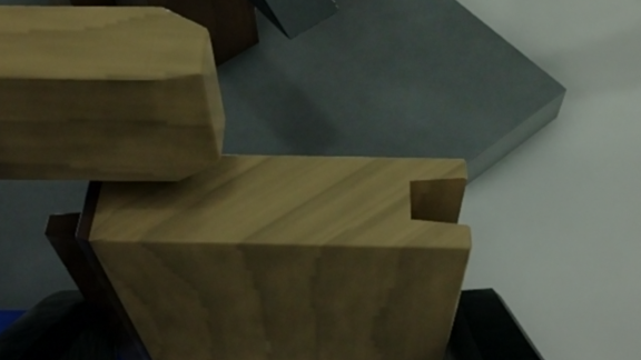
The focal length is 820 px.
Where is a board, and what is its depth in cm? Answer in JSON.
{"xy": [346, 253], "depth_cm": 6.1}
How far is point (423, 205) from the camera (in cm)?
6.7
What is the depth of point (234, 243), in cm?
6.1
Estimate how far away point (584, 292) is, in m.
0.14
